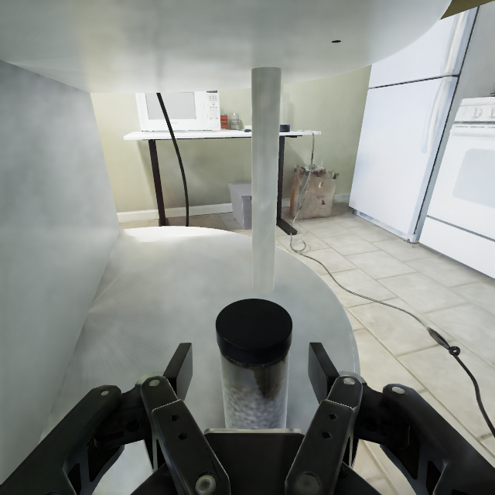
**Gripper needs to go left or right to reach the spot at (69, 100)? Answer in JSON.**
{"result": "left"}

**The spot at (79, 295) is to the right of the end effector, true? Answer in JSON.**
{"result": false}

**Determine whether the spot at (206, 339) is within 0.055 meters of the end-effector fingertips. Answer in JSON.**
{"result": false}

